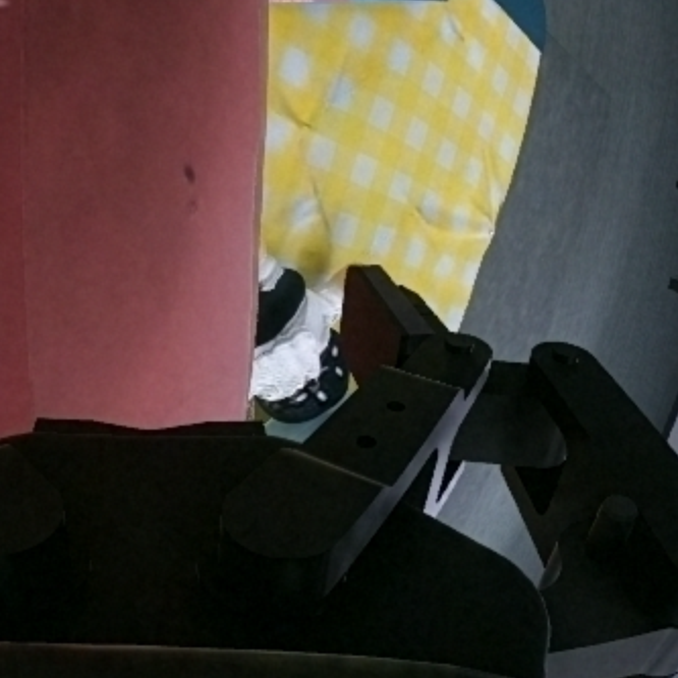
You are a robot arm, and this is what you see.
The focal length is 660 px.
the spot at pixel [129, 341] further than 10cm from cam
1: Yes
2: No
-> 1
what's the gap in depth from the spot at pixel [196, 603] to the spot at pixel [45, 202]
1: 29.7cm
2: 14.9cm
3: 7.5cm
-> 3
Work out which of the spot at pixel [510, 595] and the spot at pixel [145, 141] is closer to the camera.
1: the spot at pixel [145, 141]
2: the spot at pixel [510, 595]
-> 2
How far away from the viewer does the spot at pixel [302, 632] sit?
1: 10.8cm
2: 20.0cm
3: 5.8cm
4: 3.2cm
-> 3
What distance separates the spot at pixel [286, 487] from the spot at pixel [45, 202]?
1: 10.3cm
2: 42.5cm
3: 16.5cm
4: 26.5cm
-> 1
